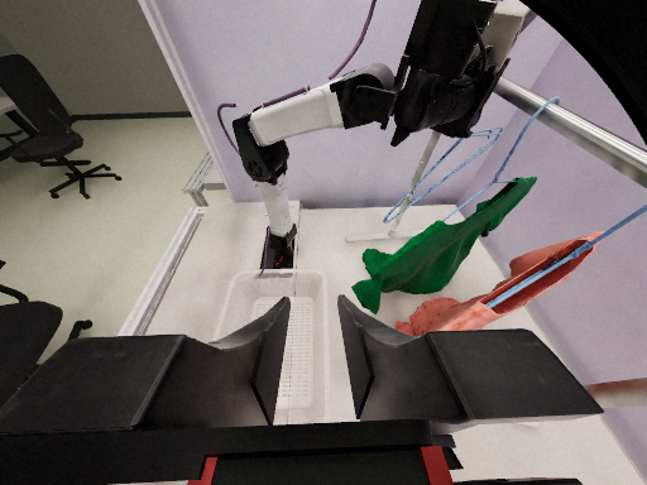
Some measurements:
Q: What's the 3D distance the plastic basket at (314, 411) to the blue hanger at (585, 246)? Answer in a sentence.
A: It's about 50.9 cm.
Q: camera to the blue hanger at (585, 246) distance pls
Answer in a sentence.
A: It's roughly 20.9 cm from the lens.
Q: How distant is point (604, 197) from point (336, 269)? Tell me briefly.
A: Approximately 67.5 cm.
